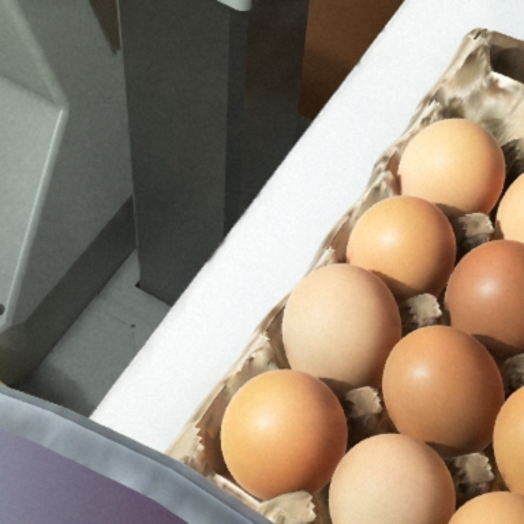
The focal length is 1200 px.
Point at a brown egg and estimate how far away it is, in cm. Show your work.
Location: (284, 442)
Edge pixels: (221, 442), (346, 424)
Size in the image = √((346 − 221)² + (442 − 424)²) = 126 px
Real size ≈ 4.5 cm
Depth = focal length × real size ÷ size in the image = 1200 × 4.5 ÷ 126 = 42.9 cm
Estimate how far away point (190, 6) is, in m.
0.91
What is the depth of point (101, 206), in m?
1.23
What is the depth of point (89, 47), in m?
1.16
